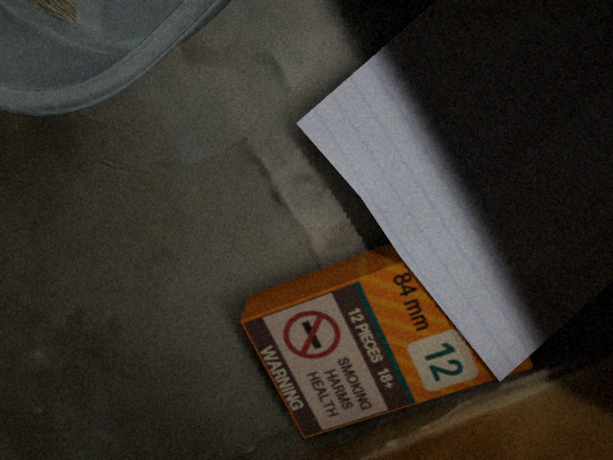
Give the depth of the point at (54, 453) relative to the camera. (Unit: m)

0.279

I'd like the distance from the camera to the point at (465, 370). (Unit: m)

0.223

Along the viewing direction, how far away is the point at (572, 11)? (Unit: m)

0.186

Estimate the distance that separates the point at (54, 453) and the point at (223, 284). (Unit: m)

0.112

